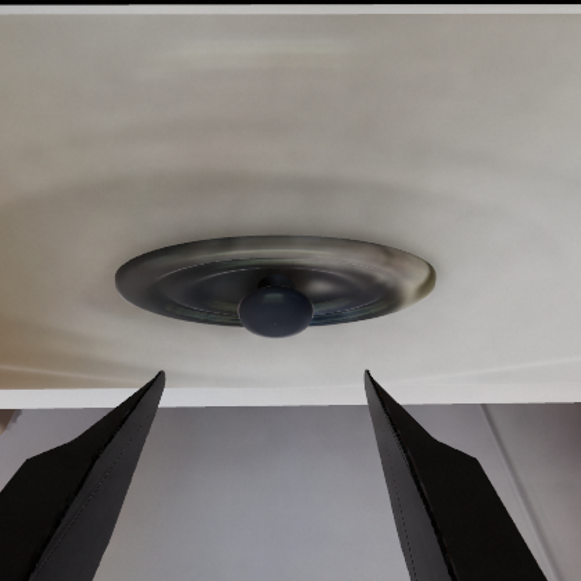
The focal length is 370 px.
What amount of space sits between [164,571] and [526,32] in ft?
1.024

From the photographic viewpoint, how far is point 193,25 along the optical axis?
0.076 m

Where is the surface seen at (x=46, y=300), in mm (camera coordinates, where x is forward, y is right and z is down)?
(148, -96, 1)

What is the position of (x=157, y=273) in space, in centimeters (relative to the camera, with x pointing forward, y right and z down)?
(13.1, -4.7, -0.8)

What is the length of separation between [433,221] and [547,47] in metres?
0.056

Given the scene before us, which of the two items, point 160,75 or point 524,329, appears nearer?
point 160,75

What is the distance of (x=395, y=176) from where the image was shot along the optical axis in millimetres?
107

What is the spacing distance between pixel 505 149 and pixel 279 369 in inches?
5.27

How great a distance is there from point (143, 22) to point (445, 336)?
0.161m

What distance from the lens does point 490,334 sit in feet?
0.555

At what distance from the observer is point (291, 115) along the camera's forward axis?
3.57 inches

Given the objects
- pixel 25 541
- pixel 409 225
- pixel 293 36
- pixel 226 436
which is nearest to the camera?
pixel 25 541

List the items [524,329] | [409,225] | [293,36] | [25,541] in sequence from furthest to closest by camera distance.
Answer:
1. [524,329]
2. [409,225]
3. [293,36]
4. [25,541]

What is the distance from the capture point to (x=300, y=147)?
98 mm

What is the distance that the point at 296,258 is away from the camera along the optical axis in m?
0.129

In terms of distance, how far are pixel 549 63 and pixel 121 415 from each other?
5.03 inches

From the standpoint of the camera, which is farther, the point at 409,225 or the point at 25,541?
the point at 409,225

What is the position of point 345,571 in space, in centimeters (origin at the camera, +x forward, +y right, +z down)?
(25.7, 3.3, 15.9)

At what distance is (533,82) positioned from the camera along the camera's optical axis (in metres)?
0.086

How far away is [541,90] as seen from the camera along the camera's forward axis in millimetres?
87

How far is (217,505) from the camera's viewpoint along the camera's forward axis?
0.276 m

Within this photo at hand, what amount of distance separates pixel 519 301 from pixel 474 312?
0.017 meters

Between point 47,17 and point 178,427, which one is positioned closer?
point 47,17
